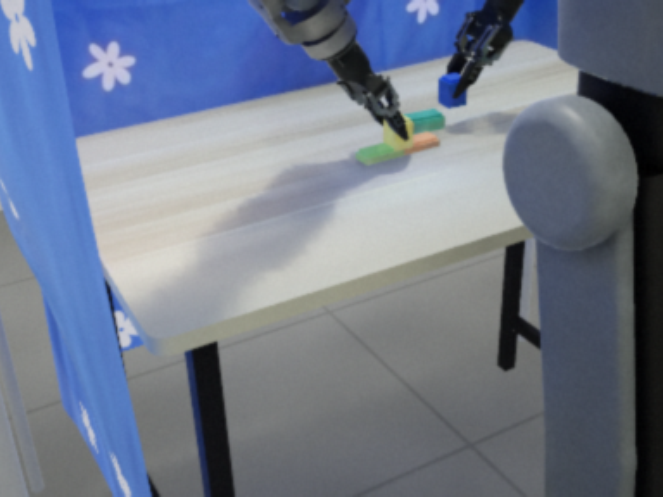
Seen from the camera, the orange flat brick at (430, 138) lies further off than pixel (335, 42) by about 0.18 metres.
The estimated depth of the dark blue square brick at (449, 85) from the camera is 1.30 metres.
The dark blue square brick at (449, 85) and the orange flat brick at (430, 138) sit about 0.09 metres from each other.
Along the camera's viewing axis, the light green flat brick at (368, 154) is 1.24 metres out.
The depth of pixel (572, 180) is 0.77 metres.
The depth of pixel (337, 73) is 1.17 metres.
